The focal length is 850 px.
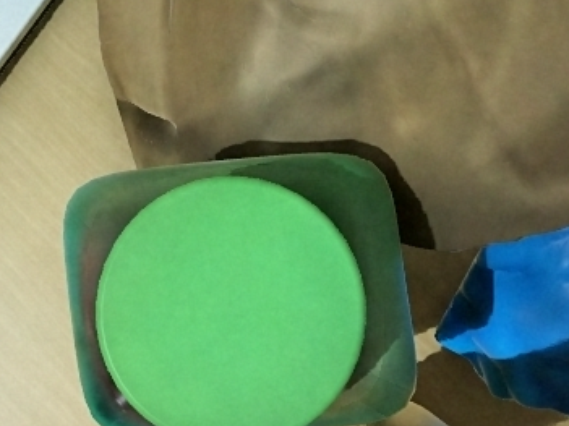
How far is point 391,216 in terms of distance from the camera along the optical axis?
0.224m

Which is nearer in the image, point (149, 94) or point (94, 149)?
point (149, 94)

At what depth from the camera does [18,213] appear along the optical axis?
1.243 ft

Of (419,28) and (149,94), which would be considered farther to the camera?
(149,94)

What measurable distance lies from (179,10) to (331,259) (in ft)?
0.500

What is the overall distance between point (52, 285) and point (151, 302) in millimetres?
207

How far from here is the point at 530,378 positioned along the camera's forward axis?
0.982 feet

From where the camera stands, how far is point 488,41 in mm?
217

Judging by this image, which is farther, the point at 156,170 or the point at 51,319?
the point at 51,319

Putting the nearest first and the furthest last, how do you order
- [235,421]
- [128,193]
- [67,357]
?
[235,421] < [128,193] < [67,357]

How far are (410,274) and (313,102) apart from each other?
14.7 cm

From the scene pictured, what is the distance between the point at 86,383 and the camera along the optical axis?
8.36 inches

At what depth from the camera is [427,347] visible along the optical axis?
38.0 cm

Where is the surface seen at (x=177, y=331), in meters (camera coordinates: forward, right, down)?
(0.185, -0.023, 0.026)

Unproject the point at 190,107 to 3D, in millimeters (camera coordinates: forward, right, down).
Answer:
(311, -34, -38)

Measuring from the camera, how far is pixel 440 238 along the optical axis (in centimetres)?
23.2

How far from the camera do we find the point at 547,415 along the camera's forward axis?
0.380m

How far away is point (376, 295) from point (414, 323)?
0.175 meters

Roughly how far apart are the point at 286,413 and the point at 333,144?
0.096 metres

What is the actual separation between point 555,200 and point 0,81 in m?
0.261

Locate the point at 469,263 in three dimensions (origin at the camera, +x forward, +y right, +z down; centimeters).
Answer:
(38.3, 8.2, 2.2)

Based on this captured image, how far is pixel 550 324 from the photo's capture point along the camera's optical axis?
0.283 metres

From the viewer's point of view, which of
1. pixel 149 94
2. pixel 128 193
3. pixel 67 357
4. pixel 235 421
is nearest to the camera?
pixel 235 421
